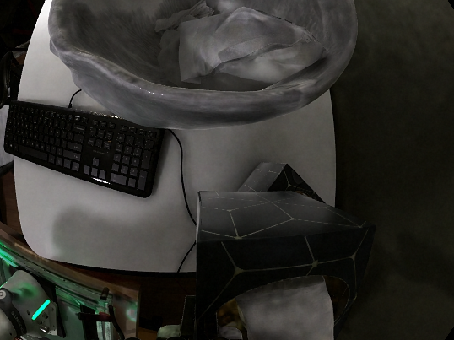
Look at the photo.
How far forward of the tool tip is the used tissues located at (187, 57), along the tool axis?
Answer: 8.5 cm
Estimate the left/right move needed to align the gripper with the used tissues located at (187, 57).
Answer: left: 1.5 cm
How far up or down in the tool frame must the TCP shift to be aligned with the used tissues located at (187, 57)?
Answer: up: 20.0 cm
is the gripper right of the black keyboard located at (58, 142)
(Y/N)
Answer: Y
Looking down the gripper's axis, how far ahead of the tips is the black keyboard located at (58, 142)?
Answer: 24.2 cm
